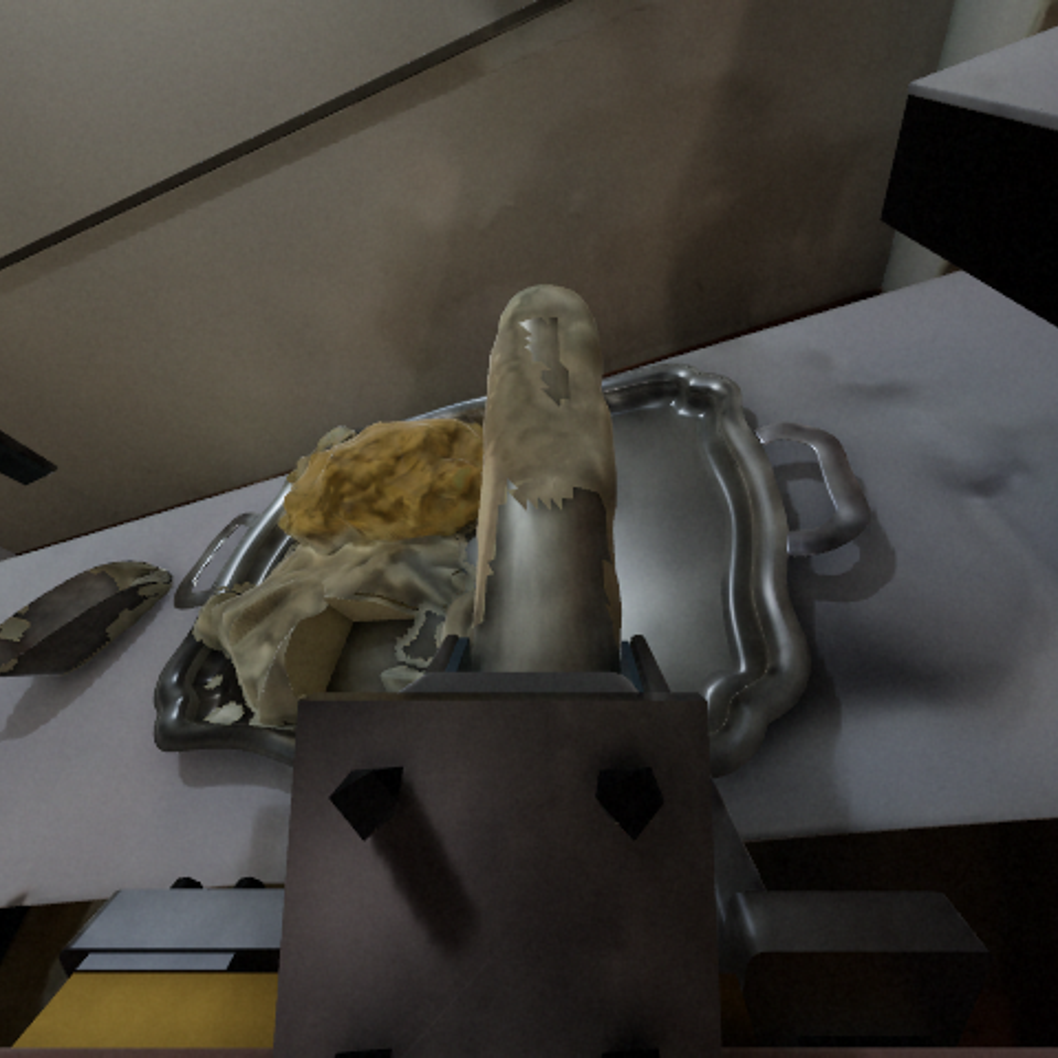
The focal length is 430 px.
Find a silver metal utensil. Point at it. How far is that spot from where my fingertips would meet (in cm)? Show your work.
Where the fingertips would meet: at (545, 670), depth: about 12.8 cm
Silver metal utensil: at (525, 583), depth: about 12.3 cm
Ahead = object depth - fingertip depth = 12.3 - 12.8 = -0.5 cm
Right of the fingertips: about -0.5 cm
Down from the fingertips: about -2.6 cm
Straight-line distance = sqrt(ahead^2 + right^2 + down^2) = sqrt((-0.5)^2 + (-0.5)^2 + (-2.6)^2) = 2.7 cm
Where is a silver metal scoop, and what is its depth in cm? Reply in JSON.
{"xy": [124, 594], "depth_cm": 42.1}
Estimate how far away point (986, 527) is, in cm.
24.8
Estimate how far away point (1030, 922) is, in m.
0.59
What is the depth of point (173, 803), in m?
0.30
